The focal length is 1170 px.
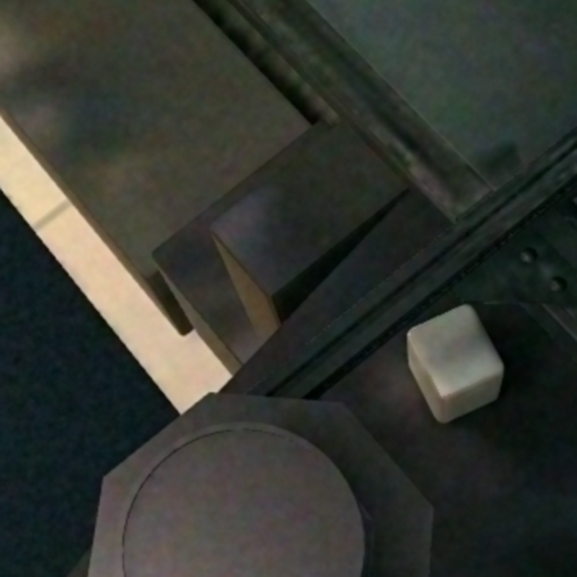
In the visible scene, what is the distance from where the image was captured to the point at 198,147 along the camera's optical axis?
125.1 centimetres

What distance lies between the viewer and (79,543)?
1325mm

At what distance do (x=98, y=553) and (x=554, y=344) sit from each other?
36.8 cm

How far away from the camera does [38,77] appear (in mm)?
1304

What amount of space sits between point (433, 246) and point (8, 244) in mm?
988

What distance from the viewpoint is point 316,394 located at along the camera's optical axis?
0.568m

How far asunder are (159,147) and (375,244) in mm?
500

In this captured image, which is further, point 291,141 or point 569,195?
point 291,141

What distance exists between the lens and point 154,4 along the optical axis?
51.96 inches

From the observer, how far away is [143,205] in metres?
1.236

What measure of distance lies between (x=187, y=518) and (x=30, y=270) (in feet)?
3.339

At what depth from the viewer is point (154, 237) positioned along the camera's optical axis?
4.006ft

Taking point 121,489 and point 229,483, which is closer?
point 229,483

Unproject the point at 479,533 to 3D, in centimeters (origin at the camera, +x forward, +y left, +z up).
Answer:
(73.8, -12.1, -15.5)

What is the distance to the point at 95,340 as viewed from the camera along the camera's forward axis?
1.408m

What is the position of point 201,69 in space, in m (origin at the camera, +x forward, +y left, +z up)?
(1.284, 0.095, 0.239)

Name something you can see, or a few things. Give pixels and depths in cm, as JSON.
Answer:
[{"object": "off-white rounded block", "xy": [468, 381], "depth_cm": 70.1}]
